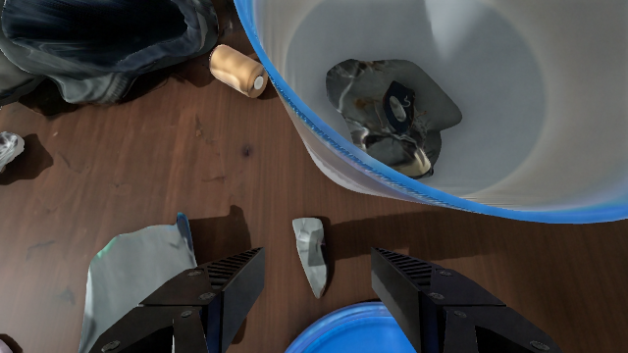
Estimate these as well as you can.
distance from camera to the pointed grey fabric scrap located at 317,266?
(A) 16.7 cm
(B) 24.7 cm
(A)
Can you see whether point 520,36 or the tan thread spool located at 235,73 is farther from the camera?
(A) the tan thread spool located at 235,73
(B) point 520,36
(A)
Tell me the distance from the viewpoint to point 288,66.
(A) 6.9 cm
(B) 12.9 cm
(B)
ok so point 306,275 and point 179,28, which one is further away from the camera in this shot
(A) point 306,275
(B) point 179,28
(B)
